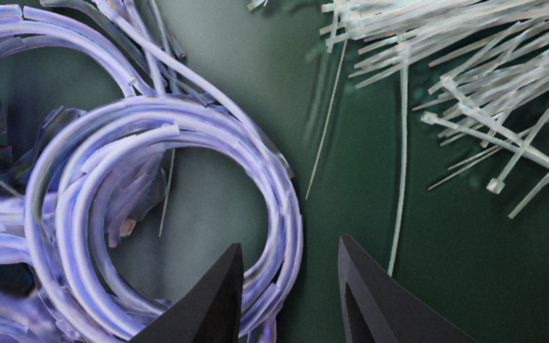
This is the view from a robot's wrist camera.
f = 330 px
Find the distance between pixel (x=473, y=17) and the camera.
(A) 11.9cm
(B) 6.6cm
(A)
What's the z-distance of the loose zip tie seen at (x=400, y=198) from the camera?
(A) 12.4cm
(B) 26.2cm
(A)
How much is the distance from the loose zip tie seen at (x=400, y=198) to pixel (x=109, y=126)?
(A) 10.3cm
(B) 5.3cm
(A)
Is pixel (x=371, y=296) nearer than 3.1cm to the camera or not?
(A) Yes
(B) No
(B)
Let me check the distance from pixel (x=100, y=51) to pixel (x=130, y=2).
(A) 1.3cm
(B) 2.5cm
(B)
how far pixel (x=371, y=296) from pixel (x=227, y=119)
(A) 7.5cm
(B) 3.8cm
(A)
